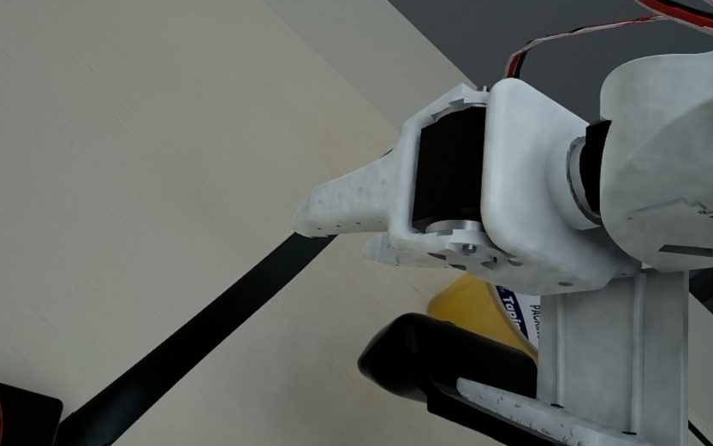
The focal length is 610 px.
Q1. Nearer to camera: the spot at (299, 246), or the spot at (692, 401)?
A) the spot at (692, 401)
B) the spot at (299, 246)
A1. B) the spot at (299, 246)

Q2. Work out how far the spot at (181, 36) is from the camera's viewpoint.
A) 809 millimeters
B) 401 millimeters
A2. B) 401 millimeters

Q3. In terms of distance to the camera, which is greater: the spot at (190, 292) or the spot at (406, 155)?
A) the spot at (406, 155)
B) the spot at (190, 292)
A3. B) the spot at (190, 292)

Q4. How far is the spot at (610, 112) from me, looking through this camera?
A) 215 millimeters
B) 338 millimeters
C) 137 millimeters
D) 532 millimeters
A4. C) 137 millimeters

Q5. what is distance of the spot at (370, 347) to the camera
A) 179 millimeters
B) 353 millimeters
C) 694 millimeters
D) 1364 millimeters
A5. A) 179 millimeters

